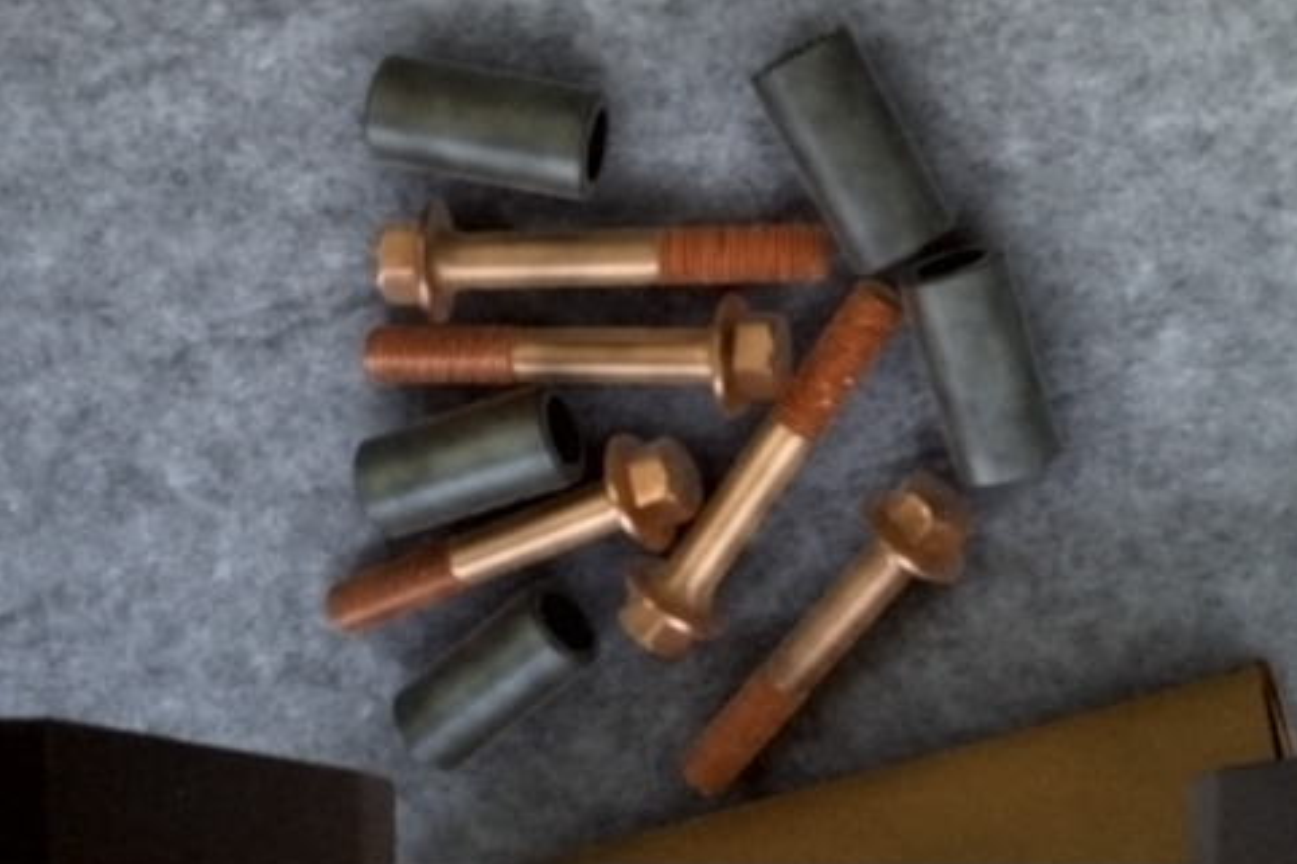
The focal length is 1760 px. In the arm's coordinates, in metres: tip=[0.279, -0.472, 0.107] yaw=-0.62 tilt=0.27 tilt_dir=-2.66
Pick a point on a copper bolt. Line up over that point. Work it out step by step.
Copper bolt: pixel (663, 469)
Where the gripper would land: (887, 445)
Error right in the picture ~ -0.036 m
Error up in the picture ~ 0.000 m
Picture right, in the arm's axes = (cos(yaw), sin(yaw)) = (cos(-0.62), sin(-0.62)) = (0.814, -0.581)
Picture up, in the arm's axes = (-sin(yaw), cos(yaw)) = (0.581, 0.814)
Move = error right * picture right + error up * picture up = -0.036 * (0.814, -0.581) + 0.000 * (0.581, 0.814) = (-0.029, 0.021) m
Target = tip + move = (0.279, -0.472) + (-0.029, 0.021) = (0.250, -0.451) m
Distance to move = sqrt((-0.029)**2 + 0.021**2) = 0.036 m
Lined up before moving (within 0.02 m)? 0.036 >= 0.02, so no
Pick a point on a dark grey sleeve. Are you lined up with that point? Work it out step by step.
Dark grey sleeve: pixel (972, 364)
Where the gripper would land: (887, 445)
Error right in the picture ~ 0.016 m
Error up in the picture ~ 0.021 m
Picture right, in the arm's axes = (cos(yaw), sin(yaw)) = (cos(-0.62), sin(-0.62)) = (0.814, -0.581)
Picture up, in the arm's axes = (-sin(yaw), cos(yaw)) = (0.581, 0.814)
Move = error right * picture right + error up * picture up = 0.016 * (0.814, -0.581) + 0.021 * (0.581, 0.814) = (0.025, 0.008) m
Target = tip + move = (0.279, -0.472) + (0.025, 0.008) = (0.304, -0.464) m
Distance to move = sqrt(0.025**2 + 0.008**2) = 0.026 m
Lined up (within 0.02 m)? 0.026 >= 0.02, so no
